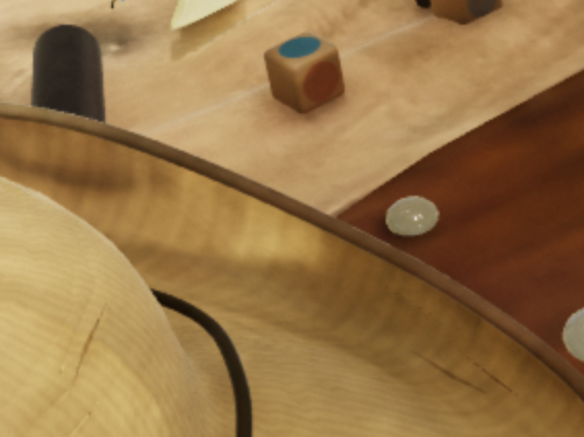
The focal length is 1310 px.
closest to lens, point column 81, row 161 or point column 444, row 427: point column 444, row 427
point column 384, row 347 vs point column 155, row 349 depth delta: 4.1 inches
point column 318, row 99 vs point column 147, row 141 nearer: point column 147, row 141
point column 554, row 413 camera range: 11.6 inches
point column 384, row 347 to point column 554, row 413 straight line: 1.9 inches
